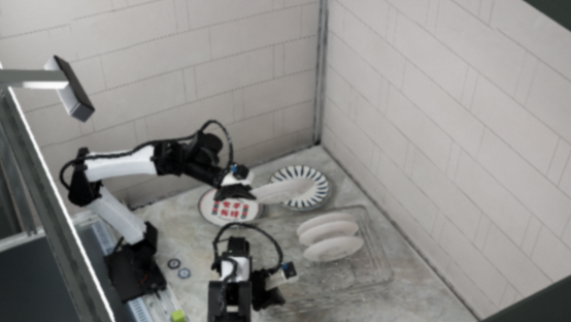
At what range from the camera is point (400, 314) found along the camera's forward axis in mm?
2029

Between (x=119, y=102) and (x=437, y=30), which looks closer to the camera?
(x=437, y=30)

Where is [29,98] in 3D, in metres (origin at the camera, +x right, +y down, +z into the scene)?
(-0.706, -0.172, 1.987)

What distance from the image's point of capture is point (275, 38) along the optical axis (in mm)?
2274

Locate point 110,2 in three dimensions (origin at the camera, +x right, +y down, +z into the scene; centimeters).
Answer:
(-47.0, -42.6, 193.9)

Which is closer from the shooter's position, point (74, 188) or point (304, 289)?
point (74, 188)

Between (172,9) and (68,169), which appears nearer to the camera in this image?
(172,9)

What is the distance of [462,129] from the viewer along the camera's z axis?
6.067 feet

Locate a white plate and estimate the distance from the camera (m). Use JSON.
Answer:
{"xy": [264, 193], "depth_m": 1.893}

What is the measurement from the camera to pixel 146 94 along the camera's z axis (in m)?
2.169

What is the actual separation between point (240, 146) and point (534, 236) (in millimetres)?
1099

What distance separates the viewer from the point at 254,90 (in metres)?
2.363

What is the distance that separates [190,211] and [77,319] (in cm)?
50.4

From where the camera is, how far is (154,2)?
6.570ft

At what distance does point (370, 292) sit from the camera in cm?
208.5

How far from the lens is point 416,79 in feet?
6.435

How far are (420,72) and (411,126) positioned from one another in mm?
189

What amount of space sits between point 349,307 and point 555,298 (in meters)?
1.113
